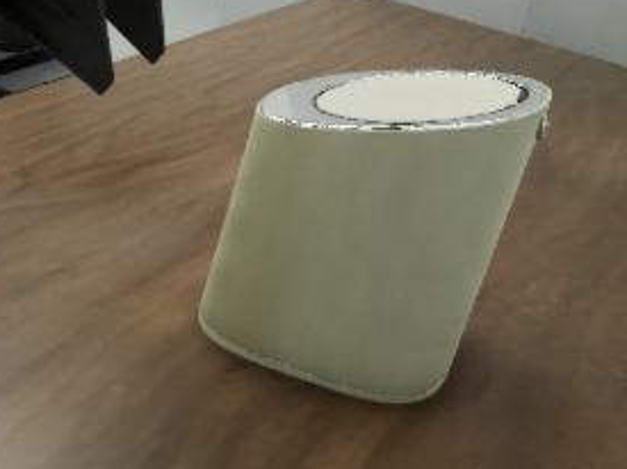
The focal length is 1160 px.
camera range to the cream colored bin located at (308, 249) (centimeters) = 57
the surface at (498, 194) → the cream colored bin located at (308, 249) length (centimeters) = 9
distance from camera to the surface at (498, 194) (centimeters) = 56
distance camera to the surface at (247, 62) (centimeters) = 108
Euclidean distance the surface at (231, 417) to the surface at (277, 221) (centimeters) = 10
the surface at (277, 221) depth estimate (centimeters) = 57
